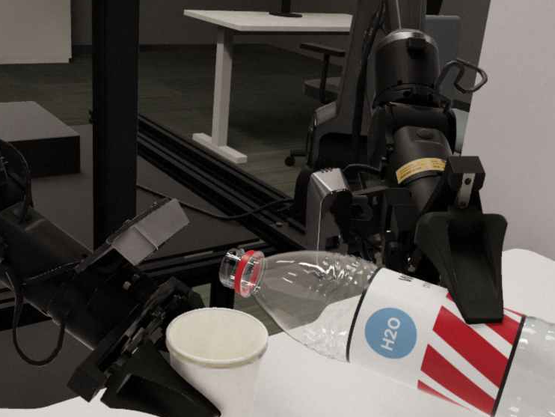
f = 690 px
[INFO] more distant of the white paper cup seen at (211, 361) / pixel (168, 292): pixel (168, 292)
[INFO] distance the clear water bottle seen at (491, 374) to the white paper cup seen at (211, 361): 181 mm
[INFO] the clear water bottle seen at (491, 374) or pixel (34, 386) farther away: pixel (34, 386)
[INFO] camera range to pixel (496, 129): 1135 mm
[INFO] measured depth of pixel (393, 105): 571 mm
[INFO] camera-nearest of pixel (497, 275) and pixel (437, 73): pixel (497, 275)
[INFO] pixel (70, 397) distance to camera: 1084 mm
